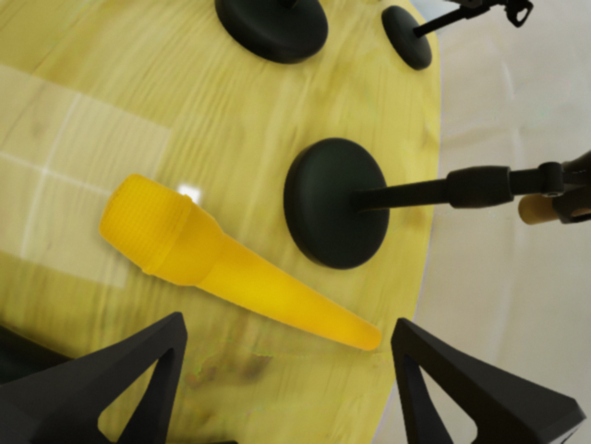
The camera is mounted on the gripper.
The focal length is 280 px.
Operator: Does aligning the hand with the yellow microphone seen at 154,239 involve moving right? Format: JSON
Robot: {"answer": false}
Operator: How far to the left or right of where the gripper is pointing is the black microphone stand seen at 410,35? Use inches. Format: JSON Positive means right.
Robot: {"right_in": 6.4}
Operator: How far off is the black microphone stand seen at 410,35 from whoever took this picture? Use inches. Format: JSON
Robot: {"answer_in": 12.2}
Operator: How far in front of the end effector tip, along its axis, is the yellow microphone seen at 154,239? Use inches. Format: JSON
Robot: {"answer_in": 0.9}
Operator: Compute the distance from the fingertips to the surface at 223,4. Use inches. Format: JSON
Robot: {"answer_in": 8.8}
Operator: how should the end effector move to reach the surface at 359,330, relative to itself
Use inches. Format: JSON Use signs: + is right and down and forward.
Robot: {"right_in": 2.1, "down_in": 3.2, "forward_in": 3.2}
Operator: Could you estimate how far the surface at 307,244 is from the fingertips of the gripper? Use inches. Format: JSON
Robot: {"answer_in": 3.9}
